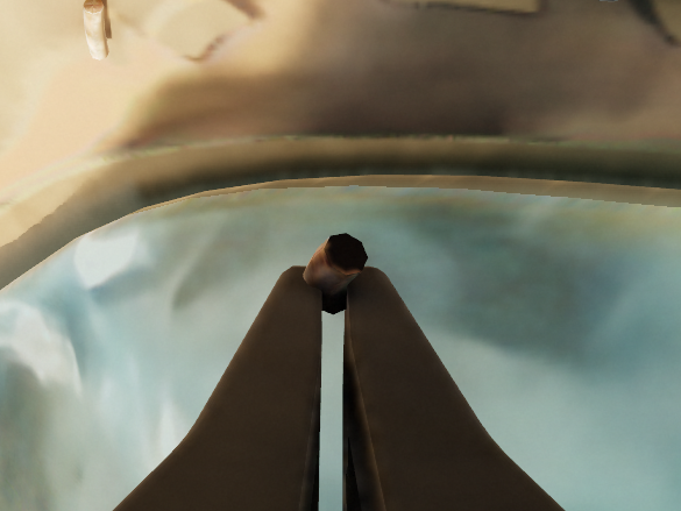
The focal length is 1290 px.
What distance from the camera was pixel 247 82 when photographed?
5.18 inches

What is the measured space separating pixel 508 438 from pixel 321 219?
0.03m

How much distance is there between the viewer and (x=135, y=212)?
0.514 feet

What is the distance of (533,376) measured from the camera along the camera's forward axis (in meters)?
0.14

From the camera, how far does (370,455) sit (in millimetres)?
83

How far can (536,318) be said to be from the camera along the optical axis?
0.457ft

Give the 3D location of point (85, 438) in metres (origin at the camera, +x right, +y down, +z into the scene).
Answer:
(-0.031, 0.022, 0.154)

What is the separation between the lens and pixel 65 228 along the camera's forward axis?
0.17 metres

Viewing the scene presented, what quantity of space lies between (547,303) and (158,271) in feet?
0.14

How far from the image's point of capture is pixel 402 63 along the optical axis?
0.13 metres

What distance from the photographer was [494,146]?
14.6 centimetres

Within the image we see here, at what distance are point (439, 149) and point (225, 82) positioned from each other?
2.8cm

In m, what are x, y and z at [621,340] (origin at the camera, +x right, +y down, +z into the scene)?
(0.029, 0.009, 0.139)
